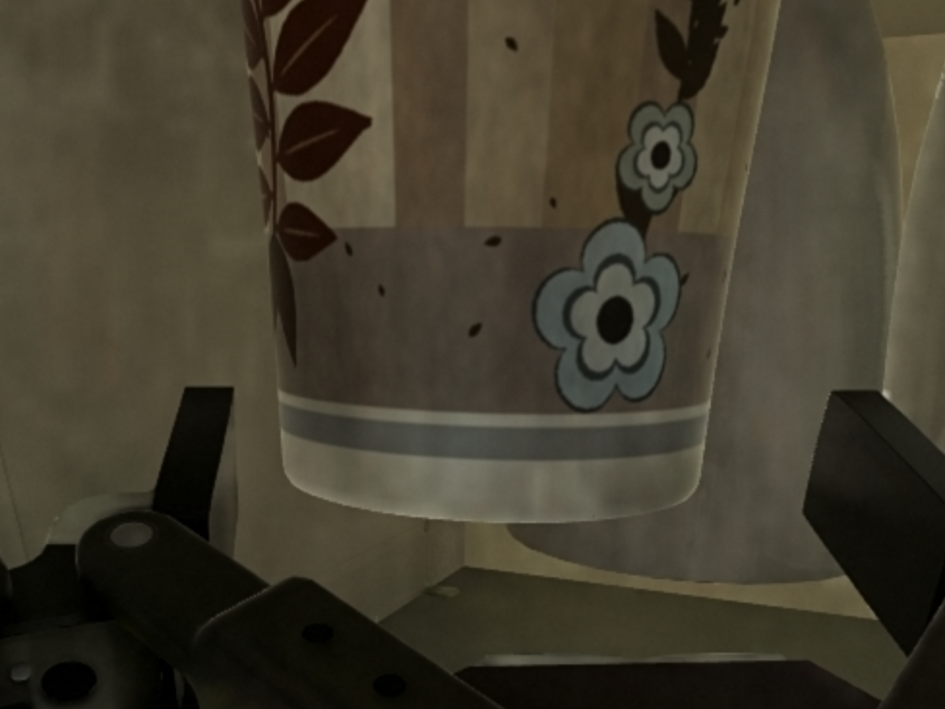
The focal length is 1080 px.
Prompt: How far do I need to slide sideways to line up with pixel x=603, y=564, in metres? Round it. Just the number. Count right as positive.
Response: 0.03

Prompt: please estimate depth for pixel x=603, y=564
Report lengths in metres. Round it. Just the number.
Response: 0.25

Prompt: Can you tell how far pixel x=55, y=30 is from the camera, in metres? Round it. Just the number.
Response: 0.21

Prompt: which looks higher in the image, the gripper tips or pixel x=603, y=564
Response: the gripper tips

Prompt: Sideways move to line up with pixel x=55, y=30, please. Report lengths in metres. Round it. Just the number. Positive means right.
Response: -0.08

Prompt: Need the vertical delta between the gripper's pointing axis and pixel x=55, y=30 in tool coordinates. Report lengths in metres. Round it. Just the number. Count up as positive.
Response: 0.04

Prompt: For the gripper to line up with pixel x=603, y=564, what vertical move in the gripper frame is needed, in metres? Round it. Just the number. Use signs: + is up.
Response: -0.07

